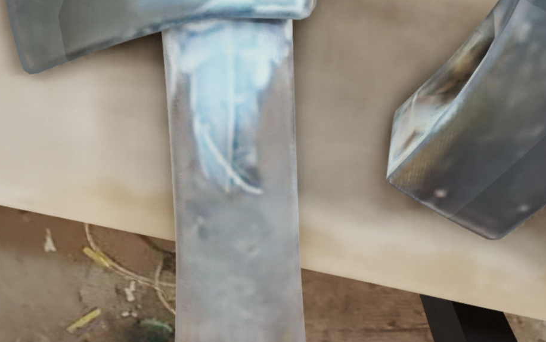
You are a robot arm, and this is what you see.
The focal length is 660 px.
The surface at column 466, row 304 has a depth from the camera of 0.505 meters.
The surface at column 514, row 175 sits 0.199 meters from the camera.
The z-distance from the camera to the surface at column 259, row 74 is 0.202 meters.
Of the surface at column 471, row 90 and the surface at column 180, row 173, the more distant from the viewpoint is the surface at column 180, row 173.
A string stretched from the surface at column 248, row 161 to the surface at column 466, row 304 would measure 0.348 meters.
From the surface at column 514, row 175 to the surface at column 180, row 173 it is 0.108 meters.
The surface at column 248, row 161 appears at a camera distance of 0.213 meters.
